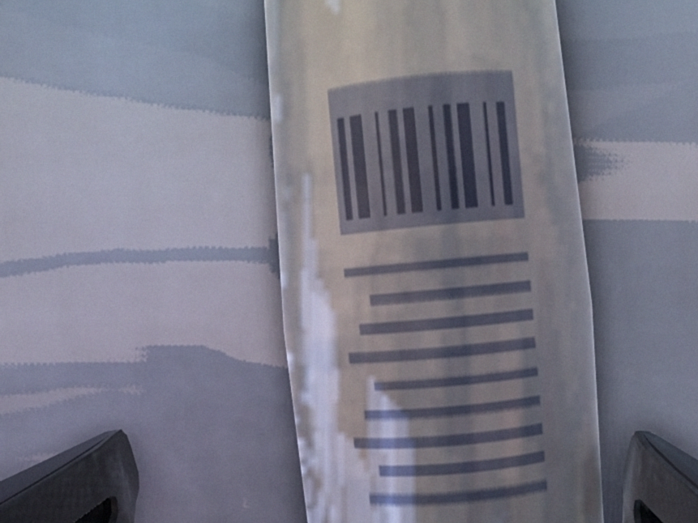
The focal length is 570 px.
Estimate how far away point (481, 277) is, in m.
0.093
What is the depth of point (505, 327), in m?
0.094
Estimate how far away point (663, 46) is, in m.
0.120
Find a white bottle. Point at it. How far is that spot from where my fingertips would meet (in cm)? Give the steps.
Where the fingertips would meet: pixel (375, 461), depth ≈ 10.6 cm
White bottle: pixel (481, 512), depth ≈ 9.5 cm
Ahead = object depth - fingertip depth = 9.5 - 10.6 = -1.1 cm
Right of the fingertips ≈ 1.9 cm
Down from the fingertips ≈ 0.5 cm
Straight-line distance = √(ahead² + right² + down²) = √((-1.1)² + 1.9² + 0.5²) = 2.3 cm
